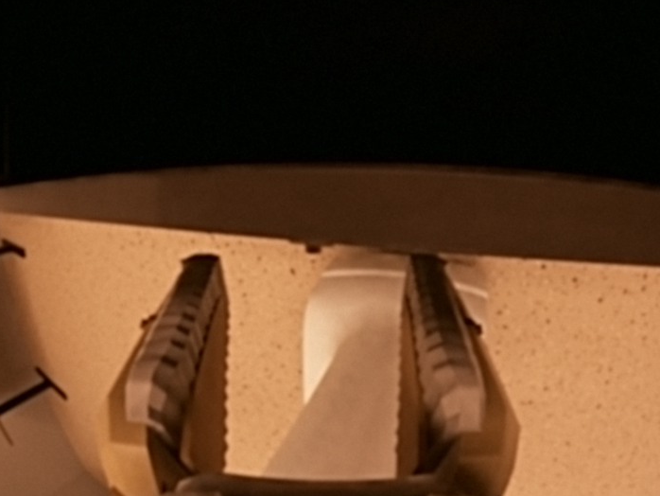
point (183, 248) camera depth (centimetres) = 110.9
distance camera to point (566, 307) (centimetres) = 72.9
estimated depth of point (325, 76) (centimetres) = 18.0
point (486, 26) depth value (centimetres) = 14.2
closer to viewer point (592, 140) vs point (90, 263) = point (592, 140)
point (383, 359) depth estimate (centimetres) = 46.8
